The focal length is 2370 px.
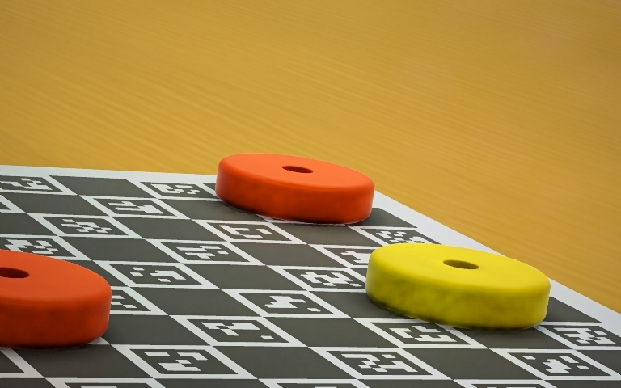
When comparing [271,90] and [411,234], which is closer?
[411,234]

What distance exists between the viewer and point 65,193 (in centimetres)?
54.7

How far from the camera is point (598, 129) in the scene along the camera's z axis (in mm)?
749

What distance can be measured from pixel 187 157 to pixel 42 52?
0.524 ft

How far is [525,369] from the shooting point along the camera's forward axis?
1.477 ft

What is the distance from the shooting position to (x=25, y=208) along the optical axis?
0.525 meters

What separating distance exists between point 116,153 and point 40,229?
155mm

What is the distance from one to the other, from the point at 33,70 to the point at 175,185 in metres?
0.210

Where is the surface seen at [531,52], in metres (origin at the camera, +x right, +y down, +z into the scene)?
(0.083, -0.053, 0.888)

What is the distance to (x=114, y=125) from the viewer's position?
2.286ft

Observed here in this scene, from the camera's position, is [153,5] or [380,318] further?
[153,5]

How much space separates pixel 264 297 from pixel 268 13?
466 mm

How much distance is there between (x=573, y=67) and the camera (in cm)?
86.3

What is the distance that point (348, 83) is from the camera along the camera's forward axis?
2.607 feet

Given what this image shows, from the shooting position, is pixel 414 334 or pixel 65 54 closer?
pixel 414 334

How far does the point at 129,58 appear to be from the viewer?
2.654 ft

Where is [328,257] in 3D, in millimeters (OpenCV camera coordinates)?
(4, 14, 521)

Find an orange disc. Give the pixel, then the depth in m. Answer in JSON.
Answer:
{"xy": [324, 189], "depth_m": 0.551}
